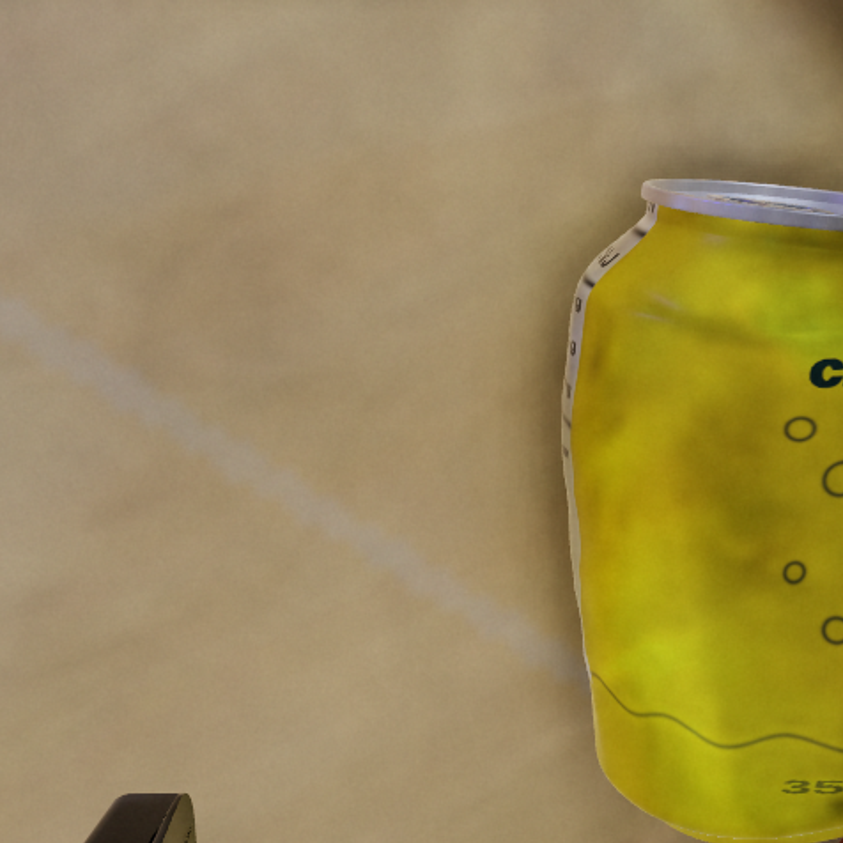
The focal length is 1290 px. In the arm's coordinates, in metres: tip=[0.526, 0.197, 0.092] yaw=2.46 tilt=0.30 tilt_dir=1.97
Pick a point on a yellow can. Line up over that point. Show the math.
Yellow can: pixel (742, 564)
Spot straight below the gripper: (409, 456)
Gap right in the image ≈ 0.050 m
Gap up in the image ≈ -0.007 m
Image right, in the arm's axes = (cos(yaw), sin(yaw)) = (cos(2.46), sin(2.46)) = (-0.777, 0.630)
Image up, in the arm's axes = (-sin(yaw), cos(yaw)) = (-0.630, -0.777)
Move = gap right * image right + gap up * image up = 0.050 * (-0.777, 0.630) + (-0.007) * (-0.630, -0.777) = (-0.034, 0.037) m
Target = tip + move = (0.526, 0.197) + (-0.034, 0.037) = (0.492, 0.234) m
Distance to move = sqrt((-0.034)^2 + 0.037^2) = 0.050 m
Already lined up (within 0.02 m)? 0.050 >= 0.02, so no
